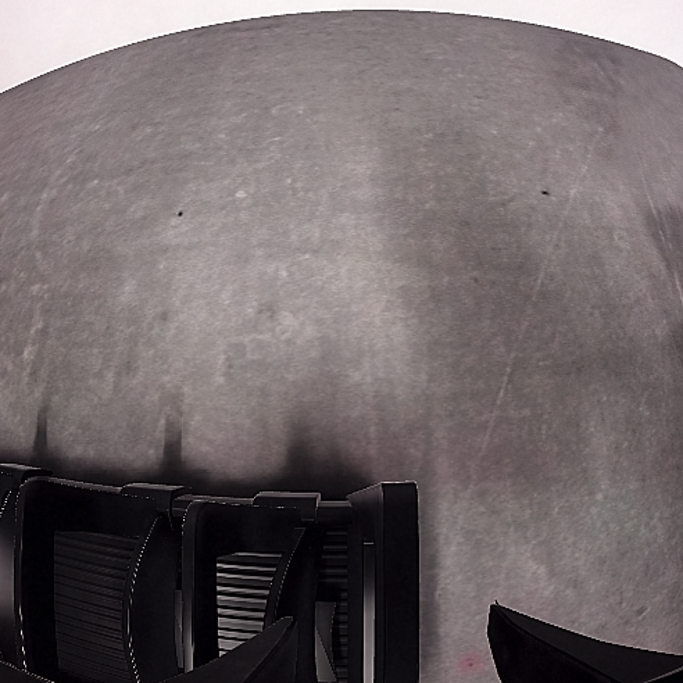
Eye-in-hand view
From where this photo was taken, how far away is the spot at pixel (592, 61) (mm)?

Roughly 314 millimetres.

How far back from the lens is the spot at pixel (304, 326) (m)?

Looks like 0.195 metres.

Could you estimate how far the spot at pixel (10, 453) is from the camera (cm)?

Close to 16.9 centimetres.

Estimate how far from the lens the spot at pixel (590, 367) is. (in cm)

I'd estimate 18.4 centimetres.

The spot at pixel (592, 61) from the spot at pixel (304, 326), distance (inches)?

I'd say 16.4 inches.

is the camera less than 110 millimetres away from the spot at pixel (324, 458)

No

